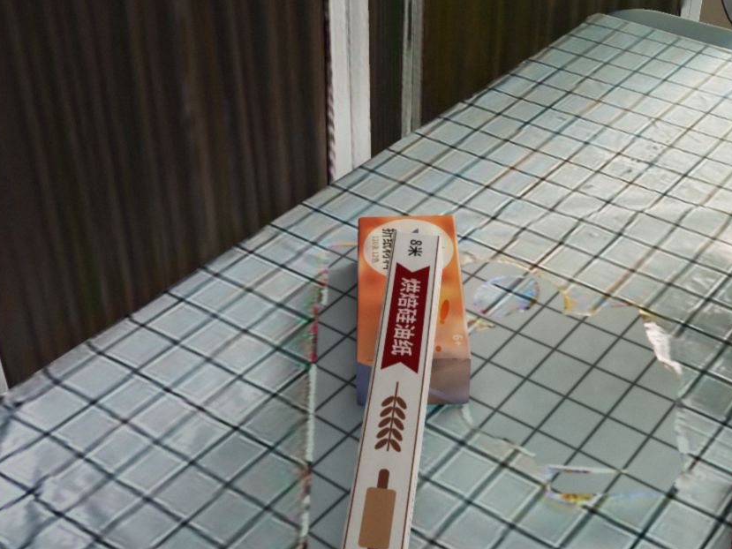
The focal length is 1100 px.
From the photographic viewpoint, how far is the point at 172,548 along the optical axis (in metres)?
0.784

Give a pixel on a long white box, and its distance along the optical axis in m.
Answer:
(405, 343), 0.838 m

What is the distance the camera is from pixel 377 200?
115.8 centimetres

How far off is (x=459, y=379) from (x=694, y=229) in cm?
35.6

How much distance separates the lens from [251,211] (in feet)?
4.207

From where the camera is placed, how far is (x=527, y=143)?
1250 mm

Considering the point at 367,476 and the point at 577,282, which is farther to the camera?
the point at 577,282

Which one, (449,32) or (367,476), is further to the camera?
(449,32)

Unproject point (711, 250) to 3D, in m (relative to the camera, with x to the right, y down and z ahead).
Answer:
(0.334, -0.023, 1.074)

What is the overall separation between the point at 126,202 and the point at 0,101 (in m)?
0.194

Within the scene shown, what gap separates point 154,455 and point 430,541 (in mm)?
231

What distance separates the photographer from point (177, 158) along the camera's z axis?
45.33 inches

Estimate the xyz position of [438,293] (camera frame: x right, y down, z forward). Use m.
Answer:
(0.059, 0.016, 0.902)

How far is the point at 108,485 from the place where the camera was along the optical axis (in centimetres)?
83.5

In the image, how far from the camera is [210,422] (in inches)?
35.05

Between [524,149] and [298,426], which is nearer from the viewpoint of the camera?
[298,426]

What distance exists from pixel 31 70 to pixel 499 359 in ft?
1.575

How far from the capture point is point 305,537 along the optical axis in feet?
2.593
